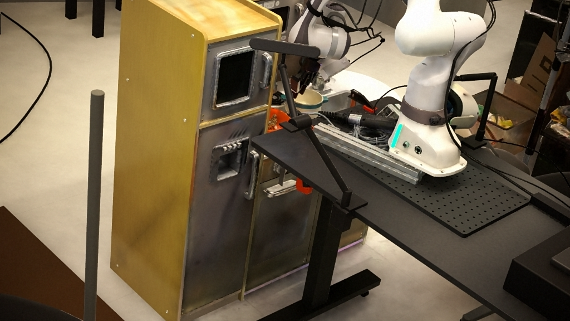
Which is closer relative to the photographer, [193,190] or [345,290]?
[193,190]

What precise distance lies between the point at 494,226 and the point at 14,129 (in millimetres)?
2260

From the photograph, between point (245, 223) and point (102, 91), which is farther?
point (245, 223)

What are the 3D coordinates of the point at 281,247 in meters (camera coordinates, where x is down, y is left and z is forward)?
(0.297, 0.011, 3.026)

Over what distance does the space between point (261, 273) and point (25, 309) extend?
1.075 m

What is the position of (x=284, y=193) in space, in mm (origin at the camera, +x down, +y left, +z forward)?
(109, 1, 2892)

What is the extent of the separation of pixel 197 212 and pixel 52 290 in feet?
2.077

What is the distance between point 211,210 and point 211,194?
0.205 feet

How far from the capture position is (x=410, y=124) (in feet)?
7.623

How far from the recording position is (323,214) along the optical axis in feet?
8.916

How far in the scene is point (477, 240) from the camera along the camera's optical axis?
7.173 feet

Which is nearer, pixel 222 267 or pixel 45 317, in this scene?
pixel 45 317

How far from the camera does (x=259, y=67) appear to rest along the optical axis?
8.262ft

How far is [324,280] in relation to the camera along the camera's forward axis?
2861mm

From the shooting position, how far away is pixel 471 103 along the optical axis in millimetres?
2525

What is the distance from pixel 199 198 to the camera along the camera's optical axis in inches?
102.52

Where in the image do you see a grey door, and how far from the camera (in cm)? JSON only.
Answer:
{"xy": [222, 200], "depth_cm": 268.0}

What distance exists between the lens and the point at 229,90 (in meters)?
2.474
